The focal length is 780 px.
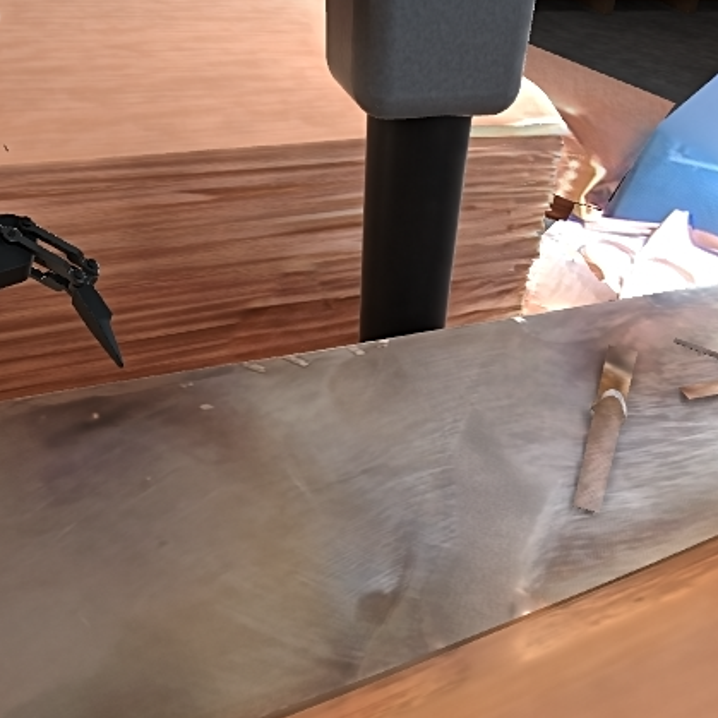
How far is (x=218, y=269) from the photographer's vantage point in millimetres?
1604

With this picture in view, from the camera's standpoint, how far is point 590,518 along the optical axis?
780 millimetres

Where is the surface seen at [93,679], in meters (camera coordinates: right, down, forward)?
(-0.206, 0.261, 0.625)

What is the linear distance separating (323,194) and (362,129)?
0.14 metres

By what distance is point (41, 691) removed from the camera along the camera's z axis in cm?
61.7

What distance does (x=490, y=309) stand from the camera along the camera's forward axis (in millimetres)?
1982

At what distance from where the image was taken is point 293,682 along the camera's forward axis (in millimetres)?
621

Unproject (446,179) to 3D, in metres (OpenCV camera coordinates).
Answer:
(0.122, -0.211, 1.028)

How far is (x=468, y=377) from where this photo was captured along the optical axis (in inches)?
38.32

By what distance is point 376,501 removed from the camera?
79.4 cm

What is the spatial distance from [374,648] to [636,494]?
0.35m

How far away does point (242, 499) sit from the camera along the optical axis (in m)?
0.79

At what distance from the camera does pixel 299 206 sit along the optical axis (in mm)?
1576

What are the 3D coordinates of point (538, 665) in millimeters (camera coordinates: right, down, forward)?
(160, 271, 632)
